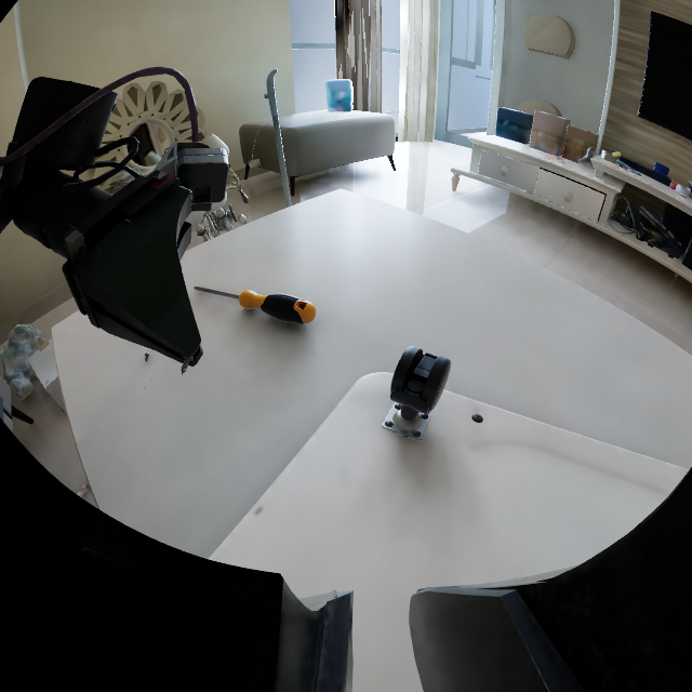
In camera coordinates, the point at 374,256 has a depth of 53.2 cm.
Between the point at 108,229 and the point at 353,430, the one more in the foreground is the point at 108,229.
The range from the camera to the point at 110,275 is 15.8 cm.
The distance separating the point at 353,430 and the point at 108,229 is roughly 22.5 cm.
From the look of it, the point at 540,503 is 20.2 cm from the camera.
The point at 687,393 has a depth from the camera of 31.1 cm.
The z-distance from the camera to the point at 437,473 is 22.6 cm.
